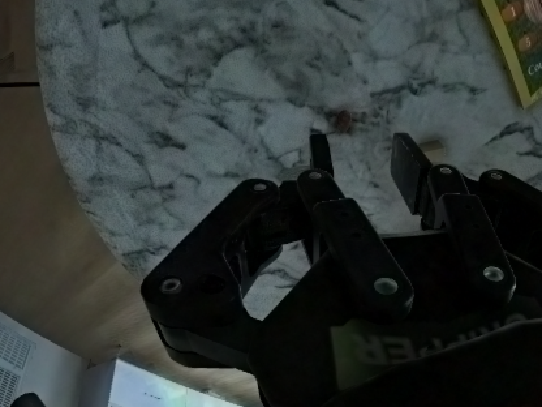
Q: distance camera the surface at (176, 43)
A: 9 inches
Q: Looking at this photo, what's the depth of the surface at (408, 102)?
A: 11 inches
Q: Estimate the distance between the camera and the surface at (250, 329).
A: 3 inches
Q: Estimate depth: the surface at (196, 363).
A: 4 inches
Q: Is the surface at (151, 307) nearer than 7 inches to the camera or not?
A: yes
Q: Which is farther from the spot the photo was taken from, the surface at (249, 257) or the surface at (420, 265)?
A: the surface at (249, 257)
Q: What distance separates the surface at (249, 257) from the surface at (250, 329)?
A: 2 inches
